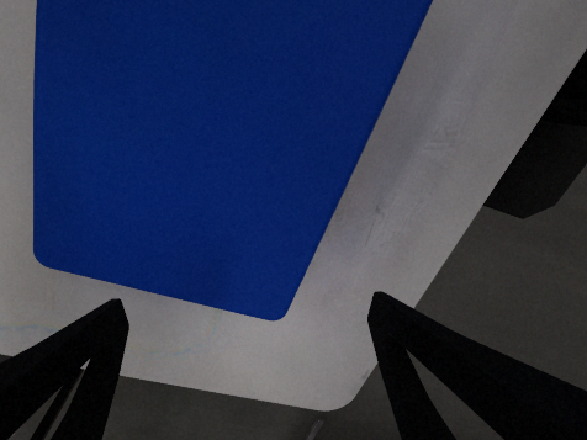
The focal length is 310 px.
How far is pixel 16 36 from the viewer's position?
0.213 meters

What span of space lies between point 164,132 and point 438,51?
0.221 m

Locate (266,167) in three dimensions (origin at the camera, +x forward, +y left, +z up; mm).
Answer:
(196, 19, 31)

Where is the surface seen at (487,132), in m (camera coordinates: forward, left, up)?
(0.302, -0.165, 0.073)

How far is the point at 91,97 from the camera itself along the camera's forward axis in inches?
6.53

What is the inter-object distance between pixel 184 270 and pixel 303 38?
159 millimetres

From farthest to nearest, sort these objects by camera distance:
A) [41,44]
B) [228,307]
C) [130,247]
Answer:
[228,307] > [130,247] > [41,44]

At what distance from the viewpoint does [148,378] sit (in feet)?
1.116

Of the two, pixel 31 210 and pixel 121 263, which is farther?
pixel 31 210

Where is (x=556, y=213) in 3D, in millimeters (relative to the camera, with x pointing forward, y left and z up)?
(1294, -964, 8)

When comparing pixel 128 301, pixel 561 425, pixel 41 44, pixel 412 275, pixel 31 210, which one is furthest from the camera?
pixel 412 275

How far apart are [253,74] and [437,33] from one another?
6.60 inches

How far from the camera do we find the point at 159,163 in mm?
184

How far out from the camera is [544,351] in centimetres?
158.1

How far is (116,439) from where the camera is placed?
1365mm

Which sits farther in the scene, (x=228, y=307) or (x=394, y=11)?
(x=228, y=307)

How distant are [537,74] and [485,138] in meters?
0.056

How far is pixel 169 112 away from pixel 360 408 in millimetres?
1760

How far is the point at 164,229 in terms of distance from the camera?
198 millimetres

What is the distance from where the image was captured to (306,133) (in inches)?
7.63

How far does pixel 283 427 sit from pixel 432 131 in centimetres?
168.9

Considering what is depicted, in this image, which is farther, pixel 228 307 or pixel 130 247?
pixel 228 307

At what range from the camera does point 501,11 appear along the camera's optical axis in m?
0.269
